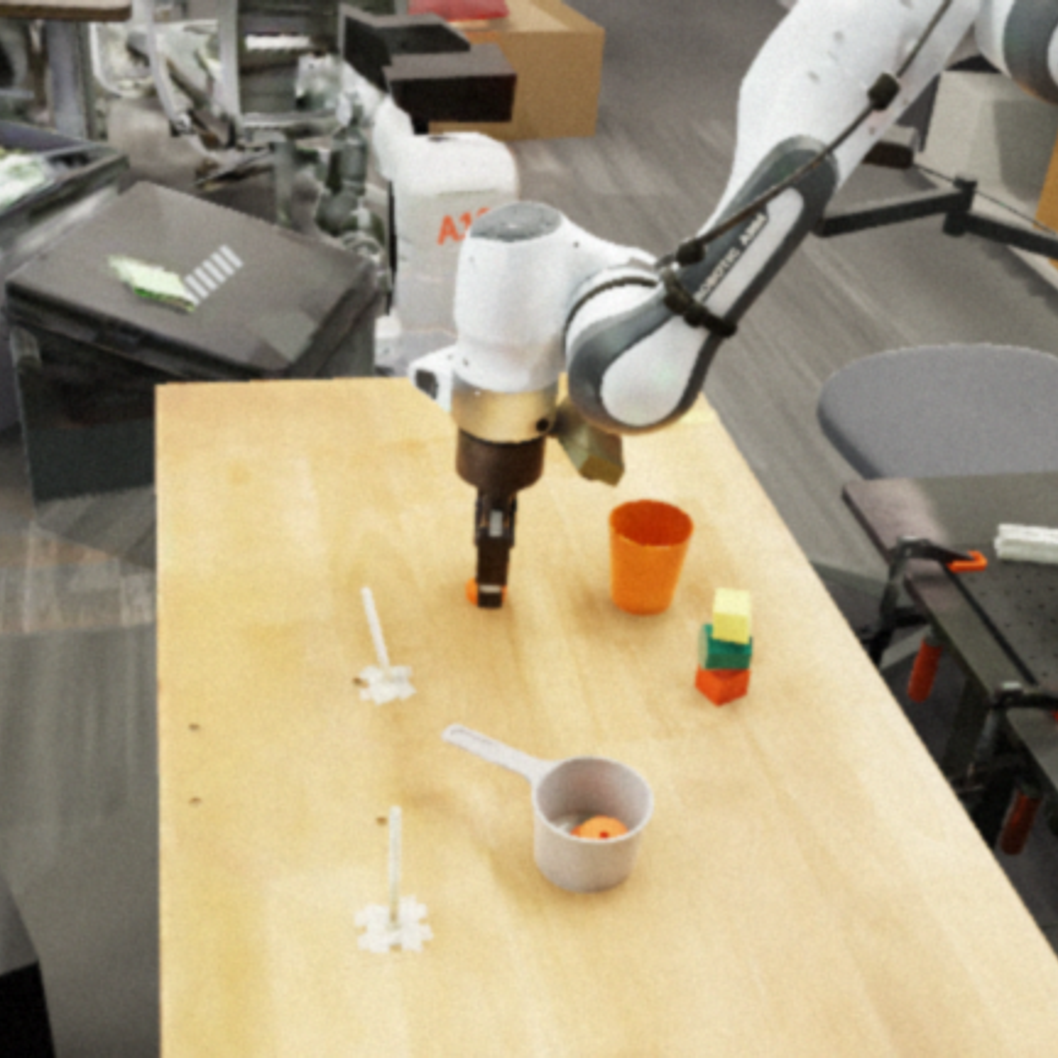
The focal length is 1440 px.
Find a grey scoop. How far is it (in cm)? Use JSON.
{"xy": [625, 794], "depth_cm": 105.7}
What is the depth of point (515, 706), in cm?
117.8
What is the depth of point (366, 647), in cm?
121.6
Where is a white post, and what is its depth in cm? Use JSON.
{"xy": [383, 922], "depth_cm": 97.3}
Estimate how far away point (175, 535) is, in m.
1.315
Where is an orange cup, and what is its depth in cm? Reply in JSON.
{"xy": [655, 535], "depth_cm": 132.2}
